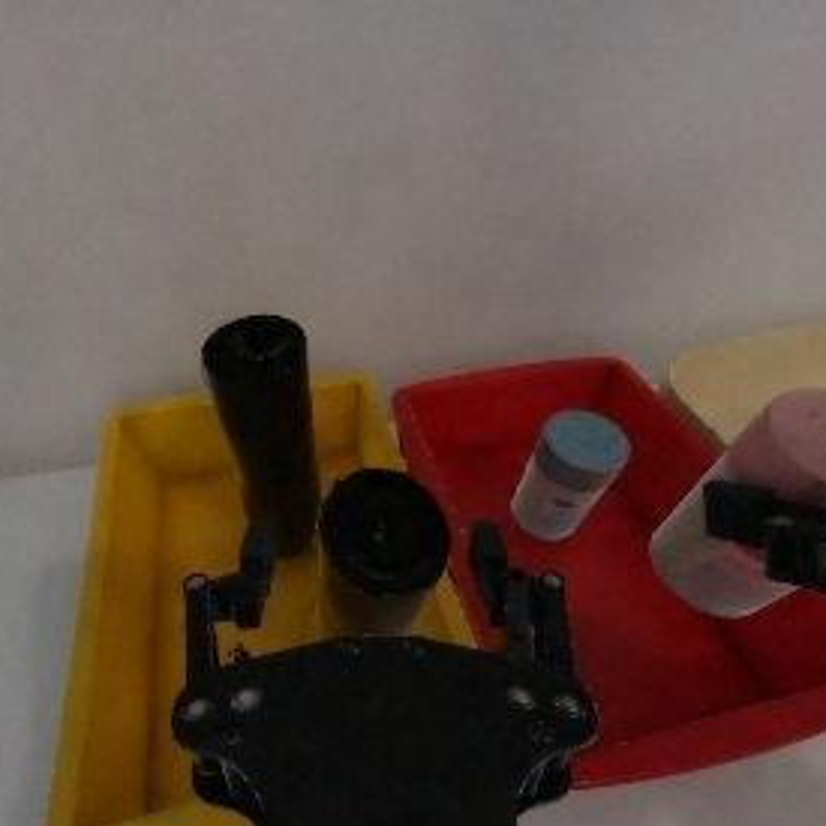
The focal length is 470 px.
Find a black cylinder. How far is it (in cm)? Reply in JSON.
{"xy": [232, 367], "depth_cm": 19.5}
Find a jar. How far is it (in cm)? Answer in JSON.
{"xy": [533, 512], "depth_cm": 31.2}
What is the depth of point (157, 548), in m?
0.321
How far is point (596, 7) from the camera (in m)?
0.218
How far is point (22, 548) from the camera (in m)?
0.325
